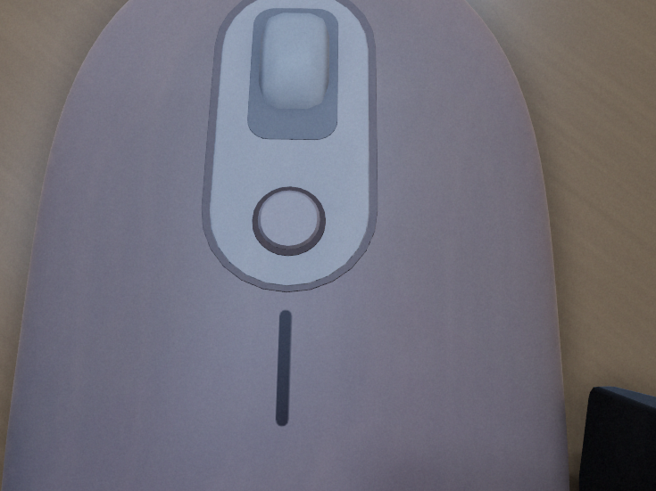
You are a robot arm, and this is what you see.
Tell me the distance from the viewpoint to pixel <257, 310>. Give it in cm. 7.9 cm.
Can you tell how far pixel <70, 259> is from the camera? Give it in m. 0.085 m.
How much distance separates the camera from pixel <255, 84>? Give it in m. 0.089 m.
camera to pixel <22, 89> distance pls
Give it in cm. 11.8 cm.
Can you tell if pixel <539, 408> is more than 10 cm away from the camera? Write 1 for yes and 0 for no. 0
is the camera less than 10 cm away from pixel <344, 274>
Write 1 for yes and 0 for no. 1
